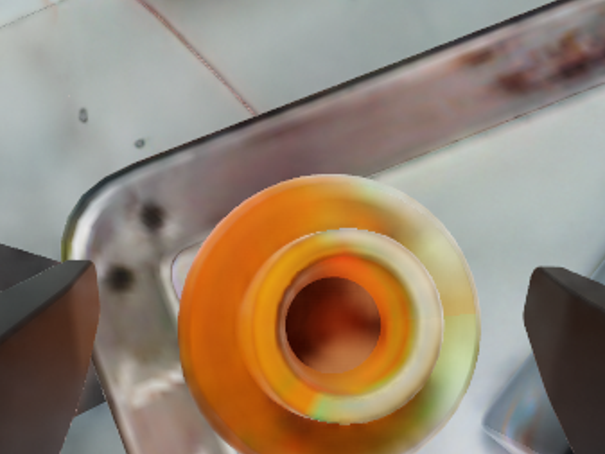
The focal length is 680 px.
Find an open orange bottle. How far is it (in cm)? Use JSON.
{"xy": [288, 284], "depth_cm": 7.2}
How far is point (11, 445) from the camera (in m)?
0.080
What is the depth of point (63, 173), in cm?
84.1
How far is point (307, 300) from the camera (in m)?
0.086
